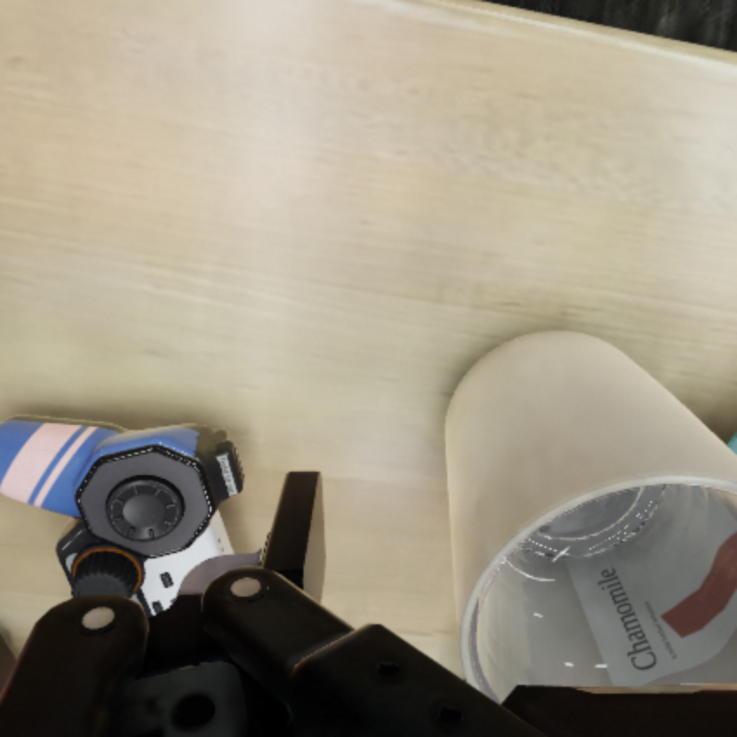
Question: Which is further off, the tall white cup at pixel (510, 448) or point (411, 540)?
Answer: point (411, 540)

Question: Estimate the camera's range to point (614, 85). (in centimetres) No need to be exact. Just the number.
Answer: 26

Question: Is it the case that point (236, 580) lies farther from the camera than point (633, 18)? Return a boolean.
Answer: false

